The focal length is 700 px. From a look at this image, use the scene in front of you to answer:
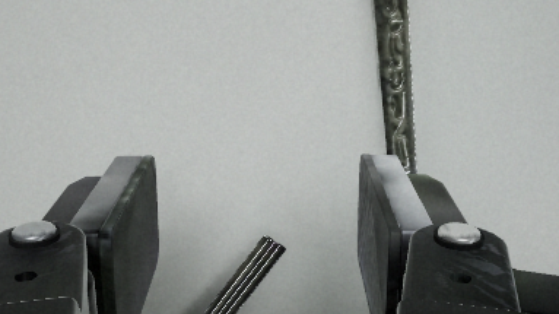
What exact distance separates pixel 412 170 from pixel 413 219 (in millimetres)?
125

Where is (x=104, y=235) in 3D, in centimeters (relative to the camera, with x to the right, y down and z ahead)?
(-2.3, 1.1, 9.3)

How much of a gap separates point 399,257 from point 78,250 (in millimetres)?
42

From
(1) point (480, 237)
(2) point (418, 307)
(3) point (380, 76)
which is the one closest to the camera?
(2) point (418, 307)

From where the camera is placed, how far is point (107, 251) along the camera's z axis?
3.67 inches

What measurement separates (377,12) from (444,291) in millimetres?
141

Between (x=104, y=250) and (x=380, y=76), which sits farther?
(x=380, y=76)

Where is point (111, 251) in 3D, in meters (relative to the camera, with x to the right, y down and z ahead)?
(-0.023, 0.013, 0.093)

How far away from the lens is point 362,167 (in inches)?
4.90

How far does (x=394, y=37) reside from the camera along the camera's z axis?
0.20 metres

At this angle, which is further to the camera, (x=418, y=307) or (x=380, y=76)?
(x=380, y=76)

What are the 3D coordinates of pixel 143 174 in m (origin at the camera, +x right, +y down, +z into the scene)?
(-0.023, 0.003, 0.117)

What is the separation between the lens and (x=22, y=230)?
0.08 m

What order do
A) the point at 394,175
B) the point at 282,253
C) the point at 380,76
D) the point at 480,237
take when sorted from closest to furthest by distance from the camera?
the point at 480,237 → the point at 394,175 → the point at 380,76 → the point at 282,253

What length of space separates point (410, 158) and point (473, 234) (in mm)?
137

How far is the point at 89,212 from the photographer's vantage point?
9.9 cm

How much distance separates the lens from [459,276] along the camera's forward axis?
7.7 centimetres

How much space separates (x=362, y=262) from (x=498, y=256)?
46mm

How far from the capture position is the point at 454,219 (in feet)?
0.34

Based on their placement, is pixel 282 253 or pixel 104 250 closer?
pixel 104 250

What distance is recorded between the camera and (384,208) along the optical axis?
10.1 cm

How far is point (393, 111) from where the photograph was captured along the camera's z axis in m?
0.21
